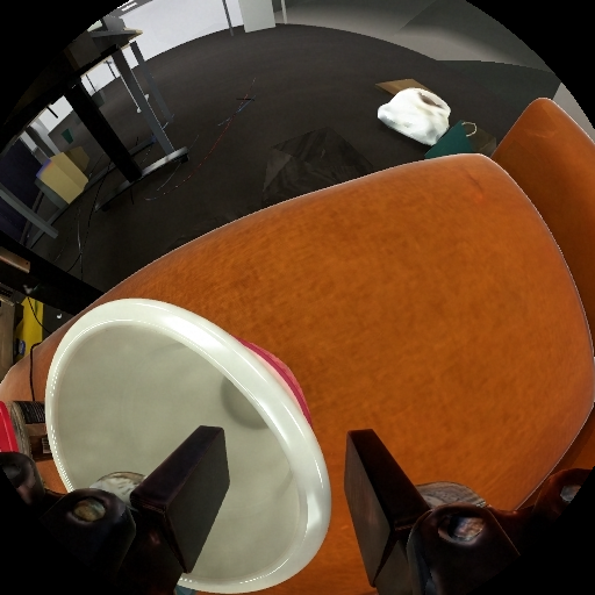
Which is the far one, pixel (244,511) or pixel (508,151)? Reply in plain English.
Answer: Pixel (508,151), I'd say.
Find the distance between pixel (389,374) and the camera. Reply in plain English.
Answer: I'd estimate 18.3 cm.
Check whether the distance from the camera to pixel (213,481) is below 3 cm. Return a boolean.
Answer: false
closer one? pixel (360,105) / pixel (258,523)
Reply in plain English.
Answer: Pixel (258,523), by the look of it.
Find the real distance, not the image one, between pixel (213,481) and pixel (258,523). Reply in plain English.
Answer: I get 3.6 cm.
